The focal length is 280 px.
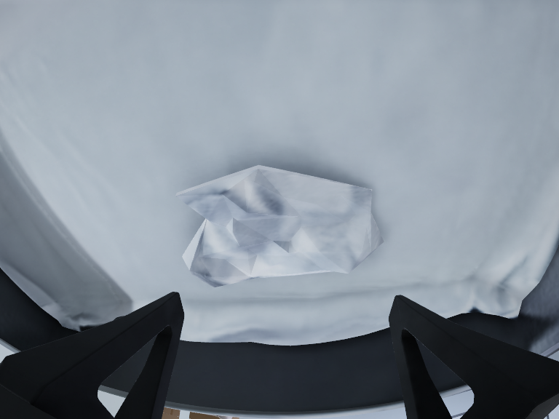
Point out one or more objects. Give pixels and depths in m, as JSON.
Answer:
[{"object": "crumpled white sheet", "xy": [272, 217], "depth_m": 0.119}]

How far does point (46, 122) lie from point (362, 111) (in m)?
0.14

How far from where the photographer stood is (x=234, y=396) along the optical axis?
0.16 m

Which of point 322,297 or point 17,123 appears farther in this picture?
point 322,297

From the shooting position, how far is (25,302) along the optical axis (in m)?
0.17

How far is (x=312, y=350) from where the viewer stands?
18.0cm

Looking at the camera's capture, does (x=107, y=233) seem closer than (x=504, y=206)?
No

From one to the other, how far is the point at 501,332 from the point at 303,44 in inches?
9.26

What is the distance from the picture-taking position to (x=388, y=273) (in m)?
0.17

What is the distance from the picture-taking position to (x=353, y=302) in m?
0.19

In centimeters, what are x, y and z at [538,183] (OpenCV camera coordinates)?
(14.8, -1.5, 11.0)

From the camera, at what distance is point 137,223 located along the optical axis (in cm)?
14.5

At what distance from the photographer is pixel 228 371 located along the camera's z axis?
0.17m

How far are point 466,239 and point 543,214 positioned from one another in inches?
2.21

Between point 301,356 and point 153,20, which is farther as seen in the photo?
point 301,356

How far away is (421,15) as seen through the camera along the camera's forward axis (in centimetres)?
6.9

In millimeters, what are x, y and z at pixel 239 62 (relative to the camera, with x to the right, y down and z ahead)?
(-14, -50, 86)

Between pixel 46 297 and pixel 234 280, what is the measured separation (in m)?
0.19
